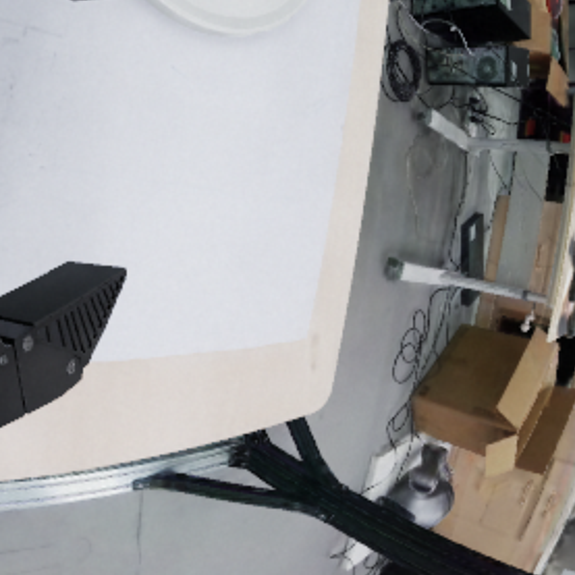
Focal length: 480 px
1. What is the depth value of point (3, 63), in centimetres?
About 20.8 cm
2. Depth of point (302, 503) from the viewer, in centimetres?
About 117.1 cm
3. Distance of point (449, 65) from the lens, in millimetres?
About 1506 mm
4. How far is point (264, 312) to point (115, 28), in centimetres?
About 24.9 cm
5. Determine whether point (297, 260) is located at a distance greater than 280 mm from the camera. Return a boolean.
True
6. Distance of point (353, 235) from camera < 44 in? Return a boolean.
True
